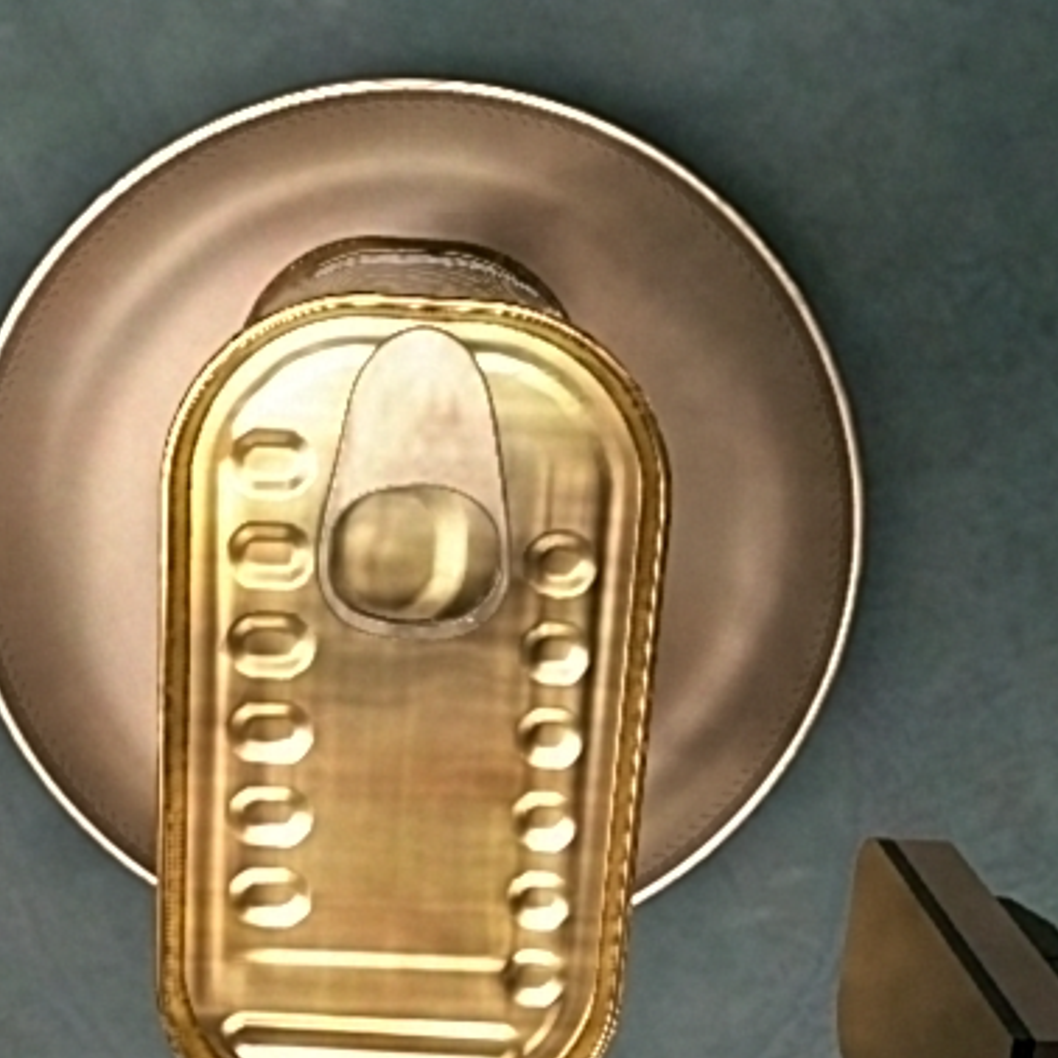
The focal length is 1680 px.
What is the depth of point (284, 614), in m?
0.182
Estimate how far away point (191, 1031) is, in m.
0.196
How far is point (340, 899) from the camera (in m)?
0.193
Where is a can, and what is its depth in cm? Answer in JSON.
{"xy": [452, 636], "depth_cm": 18.2}
